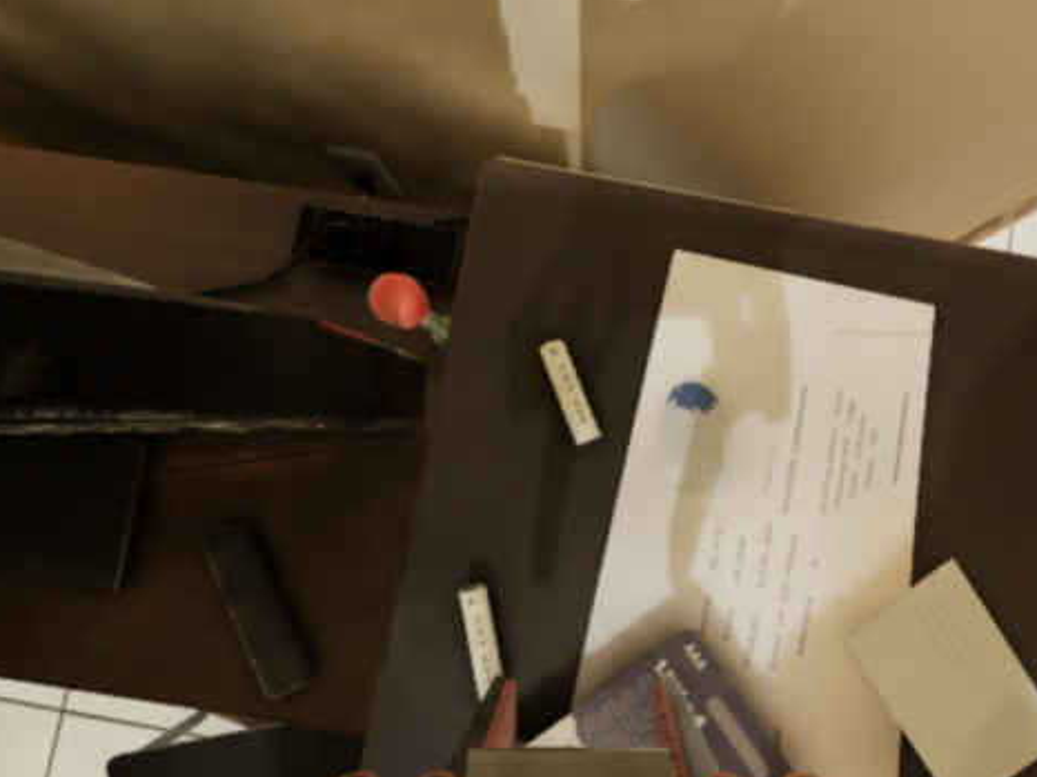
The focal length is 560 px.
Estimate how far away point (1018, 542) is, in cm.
23.3
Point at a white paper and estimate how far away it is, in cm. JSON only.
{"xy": [806, 486], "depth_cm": 23.4}
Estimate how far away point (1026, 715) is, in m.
0.227
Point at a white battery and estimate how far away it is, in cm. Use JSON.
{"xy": [475, 597], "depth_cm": 22.2}
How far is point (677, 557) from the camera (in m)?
0.231
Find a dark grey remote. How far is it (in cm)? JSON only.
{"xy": [279, 635], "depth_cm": 44.0}
